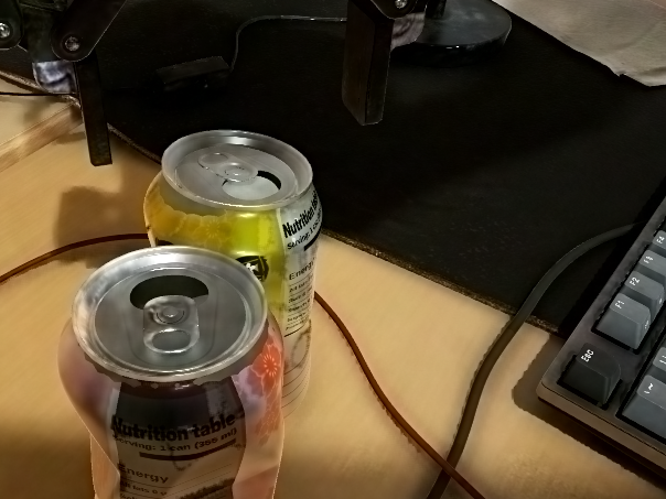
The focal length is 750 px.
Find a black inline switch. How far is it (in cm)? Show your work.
Location: (186, 75)
Endpoints: (152, 87), (230, 69)
Apparent size = sqrt((230 - 152)**2 + (87 - 69)**2) = 80 px
Actual size ~ 5.8 cm
Distance = focal length * actual size / apparent size = 750 * 5.8 / 80 = 54.4 cm
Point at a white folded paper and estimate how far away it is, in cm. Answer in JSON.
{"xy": [641, 24], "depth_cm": 62.4}
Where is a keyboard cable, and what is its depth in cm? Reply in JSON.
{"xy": [482, 376], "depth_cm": 33.5}
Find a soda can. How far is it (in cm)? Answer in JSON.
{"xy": [143, 323], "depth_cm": 20.3}
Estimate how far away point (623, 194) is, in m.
0.447
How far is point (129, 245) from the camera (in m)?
0.420
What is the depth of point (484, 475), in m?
0.303
